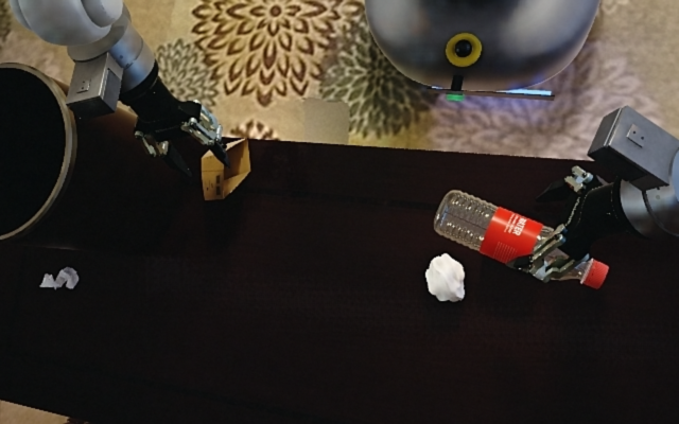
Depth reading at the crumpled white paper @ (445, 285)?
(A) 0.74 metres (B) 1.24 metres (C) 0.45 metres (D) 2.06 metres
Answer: (A) 0.74 metres
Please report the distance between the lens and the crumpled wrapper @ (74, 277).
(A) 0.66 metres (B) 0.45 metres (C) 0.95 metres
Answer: (C) 0.95 metres
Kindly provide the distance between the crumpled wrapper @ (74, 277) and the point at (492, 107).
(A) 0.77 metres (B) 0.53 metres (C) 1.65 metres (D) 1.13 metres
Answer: (D) 1.13 metres
